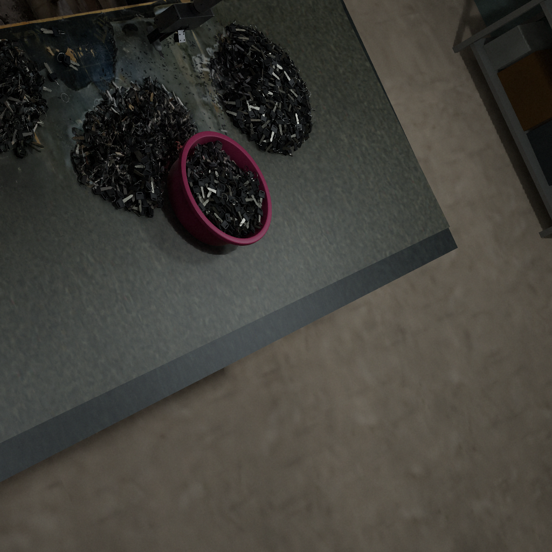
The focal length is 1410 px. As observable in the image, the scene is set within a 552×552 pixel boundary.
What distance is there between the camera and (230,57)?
13.475ft

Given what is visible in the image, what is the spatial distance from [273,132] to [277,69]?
235mm

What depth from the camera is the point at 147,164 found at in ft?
12.084

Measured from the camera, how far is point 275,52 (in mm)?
4247

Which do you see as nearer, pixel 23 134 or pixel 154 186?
pixel 23 134

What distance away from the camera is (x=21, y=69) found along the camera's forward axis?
345.6cm

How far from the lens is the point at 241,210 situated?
12.450ft

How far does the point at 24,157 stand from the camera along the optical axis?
3.408 m

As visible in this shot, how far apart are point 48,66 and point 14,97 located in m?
0.233

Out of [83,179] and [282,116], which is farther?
[282,116]

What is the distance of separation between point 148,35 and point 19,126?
62.9 cm

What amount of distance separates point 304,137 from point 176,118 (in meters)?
0.564

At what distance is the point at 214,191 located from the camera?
12.292 ft

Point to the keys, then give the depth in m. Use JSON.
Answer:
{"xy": [276, 81], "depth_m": 4.191}

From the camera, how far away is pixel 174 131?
150.34 inches

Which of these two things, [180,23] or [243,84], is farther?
[243,84]

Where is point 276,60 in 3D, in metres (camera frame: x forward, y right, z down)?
(4.227, 0.001, -0.647)

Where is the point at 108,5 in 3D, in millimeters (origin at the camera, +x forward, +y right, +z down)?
(5061, -602, -970)
